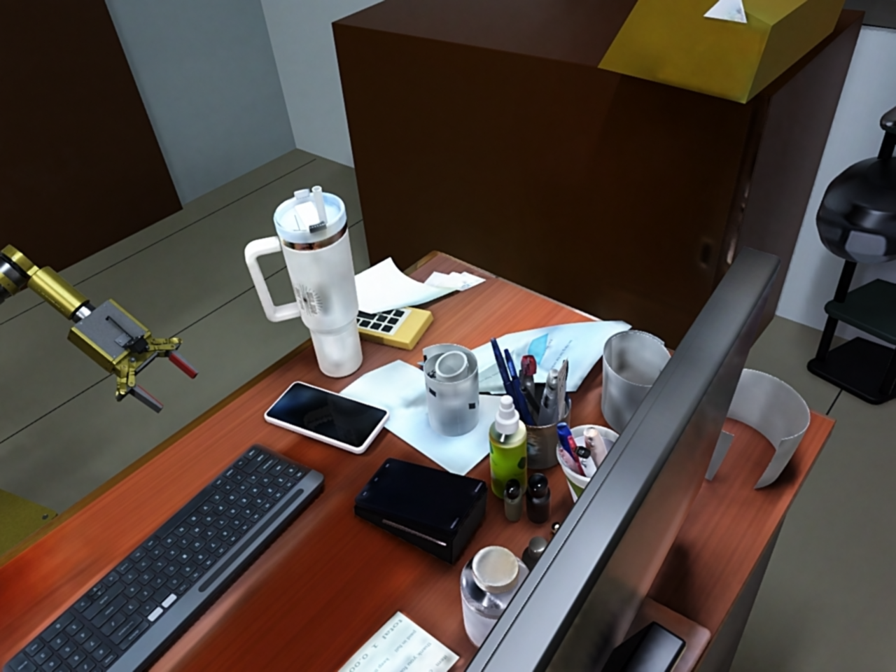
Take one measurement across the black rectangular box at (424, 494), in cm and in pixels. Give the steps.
Physical size ≈ 9.0 cm
Edge pixels: (402, 539), (438, 469)
Size in the image = √((438 - 402)² + (539 - 469)²) = 79 px
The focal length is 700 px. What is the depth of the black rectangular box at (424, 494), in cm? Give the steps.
Depth = focal length · physical size / size in the image = 700 · 9.0 / 79 = 79.7 cm
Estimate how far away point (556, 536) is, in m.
0.361
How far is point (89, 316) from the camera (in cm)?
120.4
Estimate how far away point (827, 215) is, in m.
1.554
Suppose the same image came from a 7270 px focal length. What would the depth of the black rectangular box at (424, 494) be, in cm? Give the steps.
Depth = focal length · physical size / size in the image = 7270 · 9.0 / 79 = 828.2 cm
